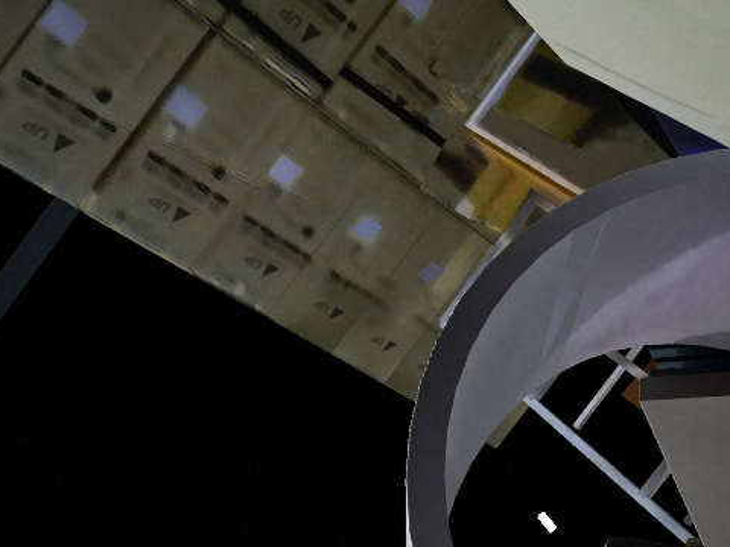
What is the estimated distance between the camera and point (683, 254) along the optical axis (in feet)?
0.499

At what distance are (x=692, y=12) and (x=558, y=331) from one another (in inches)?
36.94

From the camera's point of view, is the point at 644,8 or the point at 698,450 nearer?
the point at 698,450

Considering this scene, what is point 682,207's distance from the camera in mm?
139

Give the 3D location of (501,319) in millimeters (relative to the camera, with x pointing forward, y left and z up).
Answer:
(133, -16, -5)

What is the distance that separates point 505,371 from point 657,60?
1161mm

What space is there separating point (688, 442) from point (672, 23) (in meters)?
0.976

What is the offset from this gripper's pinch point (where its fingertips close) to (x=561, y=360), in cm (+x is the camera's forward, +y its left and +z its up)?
(7.0, -3.0, -0.9)

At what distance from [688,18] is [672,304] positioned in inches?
37.34

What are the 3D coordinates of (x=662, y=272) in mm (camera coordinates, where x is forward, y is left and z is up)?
(156, -41, 0)

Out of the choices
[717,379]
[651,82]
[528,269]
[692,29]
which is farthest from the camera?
[651,82]

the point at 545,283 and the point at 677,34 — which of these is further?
the point at 677,34

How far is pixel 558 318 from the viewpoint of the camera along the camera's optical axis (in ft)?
0.507

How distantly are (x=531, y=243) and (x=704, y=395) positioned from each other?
62 millimetres

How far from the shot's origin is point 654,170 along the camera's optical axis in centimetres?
13.4

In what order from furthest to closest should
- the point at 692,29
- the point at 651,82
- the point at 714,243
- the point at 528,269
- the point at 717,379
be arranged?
1. the point at 651,82
2. the point at 692,29
3. the point at 717,379
4. the point at 714,243
5. the point at 528,269

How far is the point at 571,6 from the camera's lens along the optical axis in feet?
4.265

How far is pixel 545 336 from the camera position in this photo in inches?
6.20

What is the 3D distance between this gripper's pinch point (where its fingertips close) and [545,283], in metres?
0.040

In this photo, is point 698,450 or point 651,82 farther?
point 651,82

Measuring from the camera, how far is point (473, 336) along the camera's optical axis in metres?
0.125

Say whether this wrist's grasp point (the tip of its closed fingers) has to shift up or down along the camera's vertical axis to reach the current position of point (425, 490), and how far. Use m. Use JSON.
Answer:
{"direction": "down", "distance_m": 0.018}

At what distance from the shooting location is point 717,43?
1053 mm

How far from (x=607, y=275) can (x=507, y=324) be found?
21 millimetres

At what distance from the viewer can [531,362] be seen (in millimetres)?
163

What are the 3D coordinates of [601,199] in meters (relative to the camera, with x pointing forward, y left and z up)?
(0.132, -0.028, 0.009)
